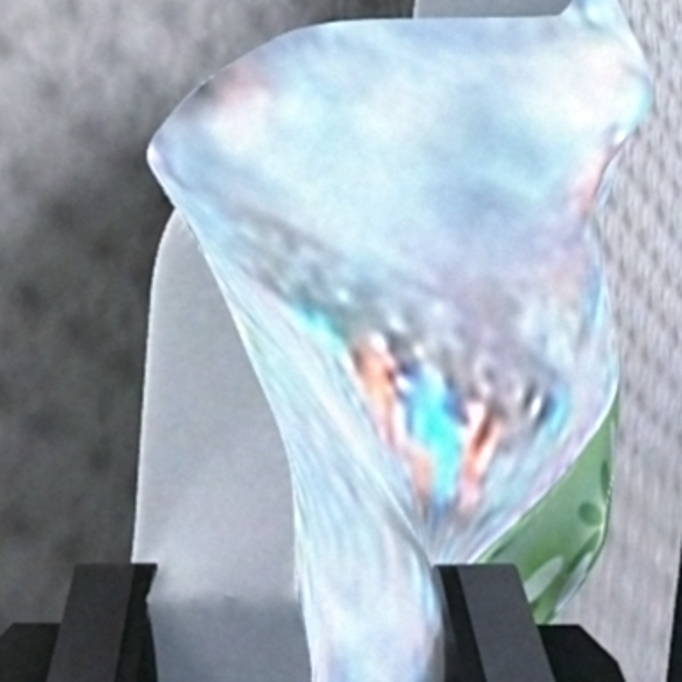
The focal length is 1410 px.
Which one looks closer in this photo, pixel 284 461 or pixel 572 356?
pixel 284 461

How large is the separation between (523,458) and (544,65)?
0.148ft

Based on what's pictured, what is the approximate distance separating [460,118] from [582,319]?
0.027 m

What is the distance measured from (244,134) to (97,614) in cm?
5.5

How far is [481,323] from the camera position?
15.3cm

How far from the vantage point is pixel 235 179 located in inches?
5.58

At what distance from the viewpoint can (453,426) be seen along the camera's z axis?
14.7cm

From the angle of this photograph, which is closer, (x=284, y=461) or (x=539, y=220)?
(x=284, y=461)

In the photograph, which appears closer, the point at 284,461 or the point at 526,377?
the point at 284,461

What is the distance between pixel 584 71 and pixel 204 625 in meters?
0.089

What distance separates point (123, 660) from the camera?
10.6cm

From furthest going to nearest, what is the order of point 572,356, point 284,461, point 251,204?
point 572,356 → point 251,204 → point 284,461

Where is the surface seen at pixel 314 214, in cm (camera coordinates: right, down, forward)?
(-0.3, -1.3, 14.6)

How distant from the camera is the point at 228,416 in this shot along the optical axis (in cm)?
11.7

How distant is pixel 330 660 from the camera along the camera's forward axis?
0.092 meters

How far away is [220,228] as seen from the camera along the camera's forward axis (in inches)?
5.31

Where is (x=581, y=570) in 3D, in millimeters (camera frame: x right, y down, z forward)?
(30, 29, 180)

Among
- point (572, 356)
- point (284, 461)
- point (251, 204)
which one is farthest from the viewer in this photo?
point (572, 356)

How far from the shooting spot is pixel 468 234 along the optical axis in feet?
0.509

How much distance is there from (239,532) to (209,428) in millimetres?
18

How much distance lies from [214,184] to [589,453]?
5.9 centimetres

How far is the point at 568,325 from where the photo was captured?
0.162 meters

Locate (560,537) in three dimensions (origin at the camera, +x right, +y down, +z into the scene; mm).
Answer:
(26, 24, 171)
